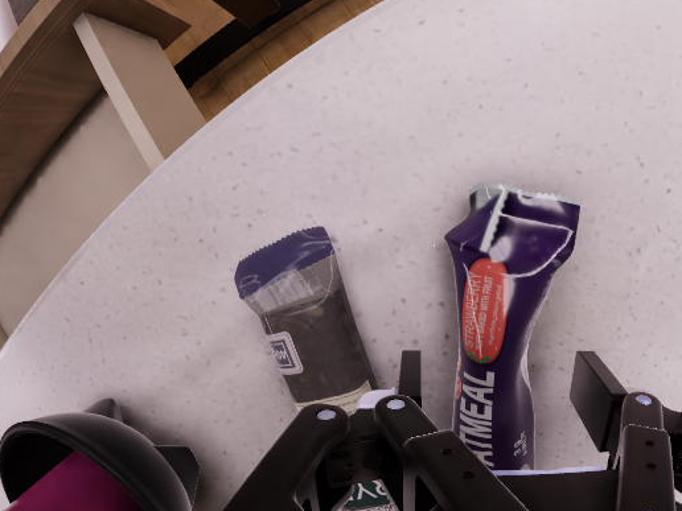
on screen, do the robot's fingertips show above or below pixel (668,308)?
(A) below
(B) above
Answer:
(A)
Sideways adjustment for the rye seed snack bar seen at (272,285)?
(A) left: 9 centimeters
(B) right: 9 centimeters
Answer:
(A)
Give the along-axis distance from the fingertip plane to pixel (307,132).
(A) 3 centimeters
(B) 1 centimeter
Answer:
(A)
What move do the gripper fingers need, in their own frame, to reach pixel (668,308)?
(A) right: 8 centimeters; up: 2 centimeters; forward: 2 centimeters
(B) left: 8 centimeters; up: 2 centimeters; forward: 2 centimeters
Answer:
(A)
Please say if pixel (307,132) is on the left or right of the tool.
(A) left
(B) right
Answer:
(A)
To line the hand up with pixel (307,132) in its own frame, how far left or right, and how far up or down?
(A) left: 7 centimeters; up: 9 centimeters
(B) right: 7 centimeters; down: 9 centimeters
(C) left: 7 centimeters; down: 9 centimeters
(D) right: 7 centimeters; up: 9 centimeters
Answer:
(A)
